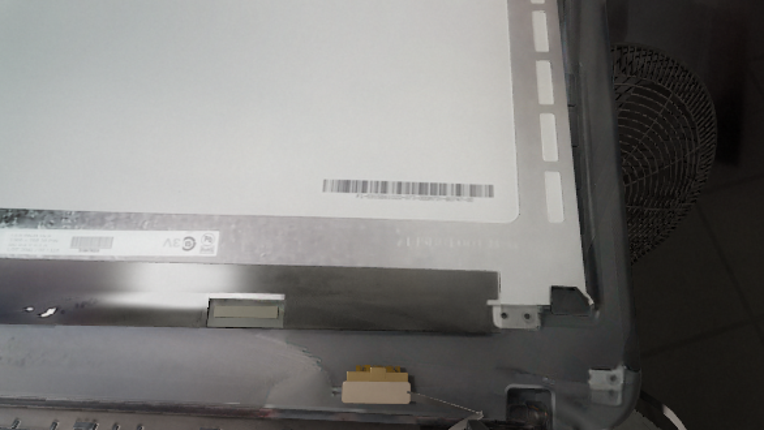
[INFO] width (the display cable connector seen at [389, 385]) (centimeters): 1.2
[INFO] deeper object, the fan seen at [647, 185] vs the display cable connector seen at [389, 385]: fan
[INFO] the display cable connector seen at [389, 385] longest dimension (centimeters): 2.2
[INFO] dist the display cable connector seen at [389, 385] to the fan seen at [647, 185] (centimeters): 82.5
